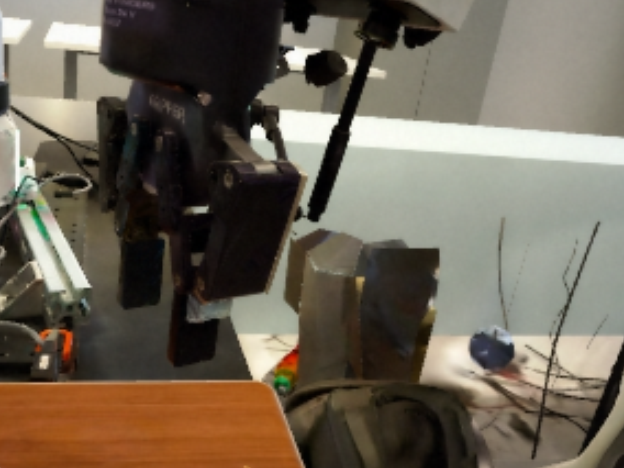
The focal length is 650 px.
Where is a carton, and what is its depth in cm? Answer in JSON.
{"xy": [365, 321], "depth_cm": 126.9}
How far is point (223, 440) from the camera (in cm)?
43.5
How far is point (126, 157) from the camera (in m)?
0.294
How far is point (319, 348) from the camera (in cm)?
131.2
